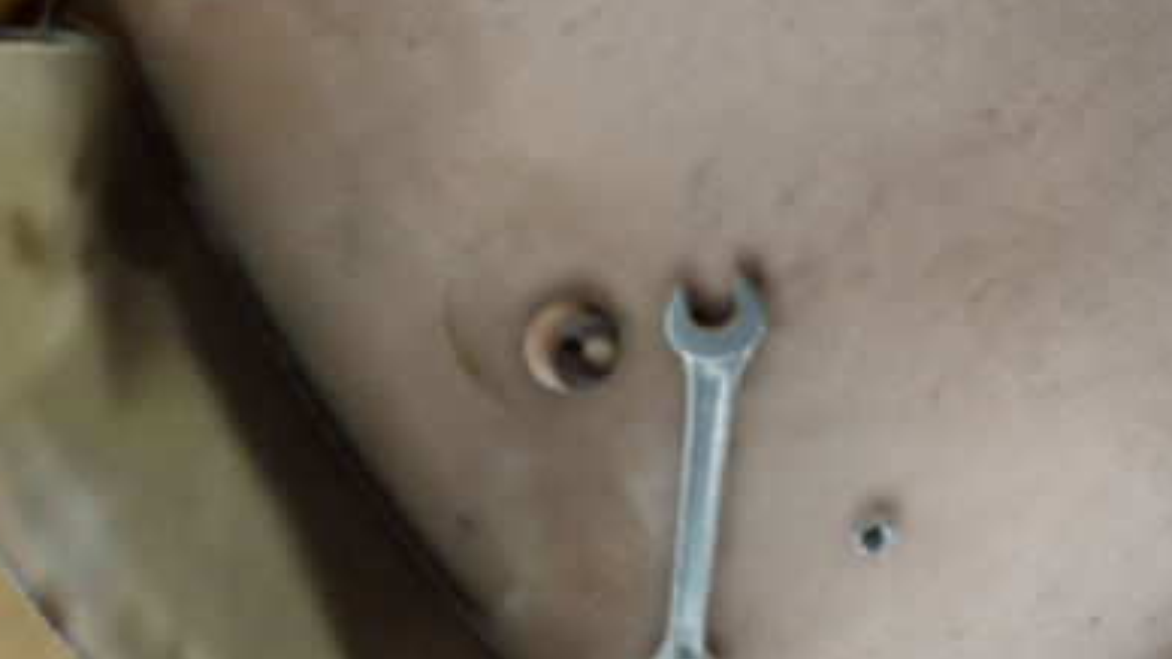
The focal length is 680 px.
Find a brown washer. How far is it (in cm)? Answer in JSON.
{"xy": [542, 337], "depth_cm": 17.8}
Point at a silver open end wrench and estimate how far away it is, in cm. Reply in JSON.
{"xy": [702, 464], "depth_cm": 19.3}
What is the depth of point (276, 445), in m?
0.167
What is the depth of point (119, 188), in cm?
13.5
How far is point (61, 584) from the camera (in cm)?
8.9
